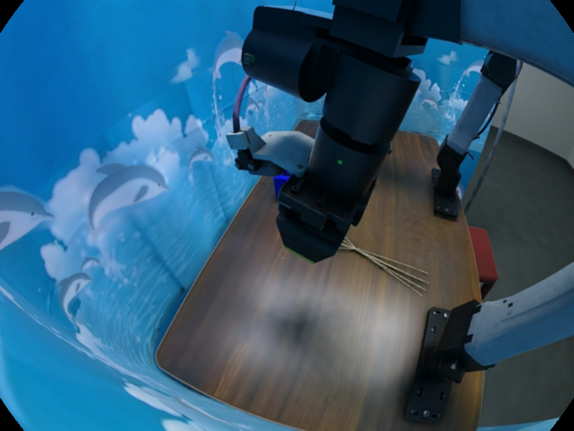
<question>Need the farther of the spot at pixel (214, 363) and the spot at pixel (342, 251) from the camera.</question>
<answer>The spot at pixel (342, 251)</answer>
<question>Which is closer: the spot at pixel (471, 100), the spot at pixel (329, 412)?</question>
<answer>The spot at pixel (329, 412)</answer>
<question>For this image, determine the depth of the spot at pixel (391, 353). Measure in mm.</question>
<answer>314 millimeters</answer>
